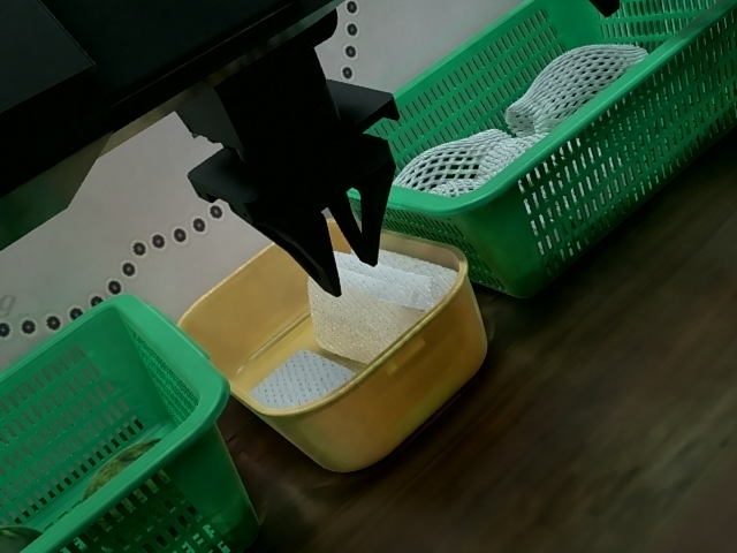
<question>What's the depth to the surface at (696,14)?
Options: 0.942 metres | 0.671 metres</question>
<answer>0.671 metres</answer>
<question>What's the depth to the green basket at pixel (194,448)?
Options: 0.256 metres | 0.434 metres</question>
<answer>0.434 metres</answer>
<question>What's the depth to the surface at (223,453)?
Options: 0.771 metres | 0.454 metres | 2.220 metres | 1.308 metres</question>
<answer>0.454 metres</answer>
